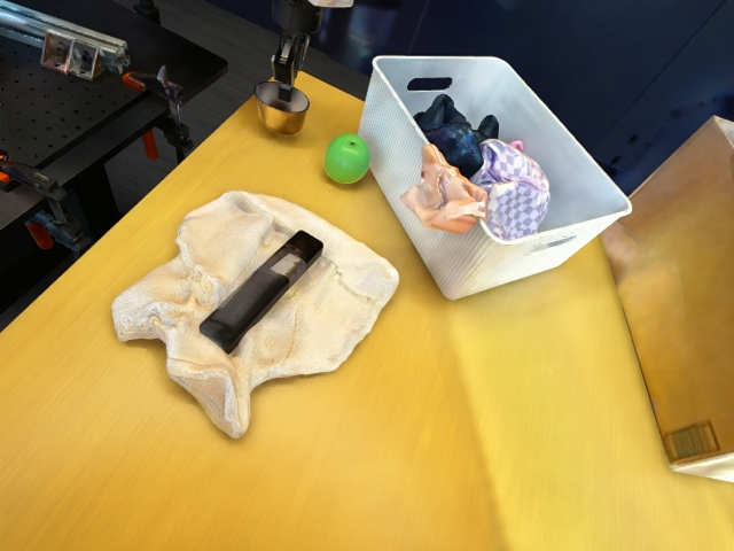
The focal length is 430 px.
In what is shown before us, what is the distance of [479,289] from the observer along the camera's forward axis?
26.74 inches

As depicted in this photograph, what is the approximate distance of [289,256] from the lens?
0.579 meters

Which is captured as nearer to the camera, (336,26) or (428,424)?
(428,424)

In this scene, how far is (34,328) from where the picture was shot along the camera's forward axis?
48.4 centimetres

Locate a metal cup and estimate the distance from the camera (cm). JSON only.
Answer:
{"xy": [272, 109], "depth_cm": 69.5}

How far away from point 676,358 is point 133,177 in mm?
1631

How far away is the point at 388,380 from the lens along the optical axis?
0.566 meters

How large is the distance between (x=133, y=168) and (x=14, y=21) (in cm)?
91.6

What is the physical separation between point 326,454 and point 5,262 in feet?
3.675

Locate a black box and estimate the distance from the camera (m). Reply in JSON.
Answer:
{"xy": [263, 292], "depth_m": 0.534}

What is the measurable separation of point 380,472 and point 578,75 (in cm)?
206.6

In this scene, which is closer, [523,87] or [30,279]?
[523,87]

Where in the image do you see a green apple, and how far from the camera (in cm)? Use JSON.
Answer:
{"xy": [341, 154], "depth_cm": 68.7}

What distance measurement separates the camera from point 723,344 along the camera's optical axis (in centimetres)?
56.6

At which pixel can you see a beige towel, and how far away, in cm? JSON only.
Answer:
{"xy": [162, 296], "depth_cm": 50.1}

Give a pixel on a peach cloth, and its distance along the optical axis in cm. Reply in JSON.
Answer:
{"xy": [451, 216], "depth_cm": 53.3}

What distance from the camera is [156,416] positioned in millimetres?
470

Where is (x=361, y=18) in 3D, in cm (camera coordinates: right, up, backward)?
(-2.5, 123.0, -205.3)

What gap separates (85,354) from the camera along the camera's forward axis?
0.484m

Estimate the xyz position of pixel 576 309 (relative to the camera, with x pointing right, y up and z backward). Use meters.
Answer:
(0.356, -0.058, -0.728)

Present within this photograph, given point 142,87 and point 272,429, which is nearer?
point 272,429

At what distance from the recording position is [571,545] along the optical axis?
51.5cm
